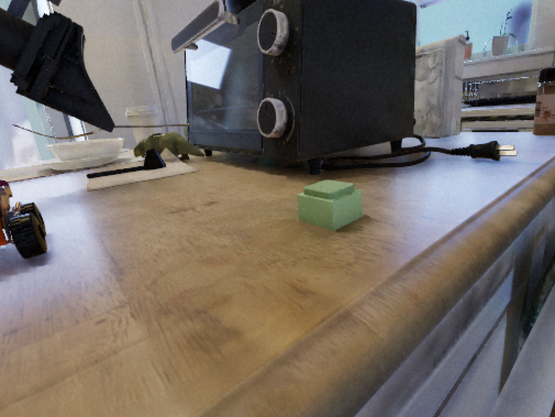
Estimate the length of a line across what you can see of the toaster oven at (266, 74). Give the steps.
Physical size ≈ 39.1 cm
Endpoints: (185, 74), (415, 74)
Size in pixels = 415 - 185 = 230 px
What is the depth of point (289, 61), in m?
0.311
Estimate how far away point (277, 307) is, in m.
0.118
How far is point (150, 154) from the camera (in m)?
0.478
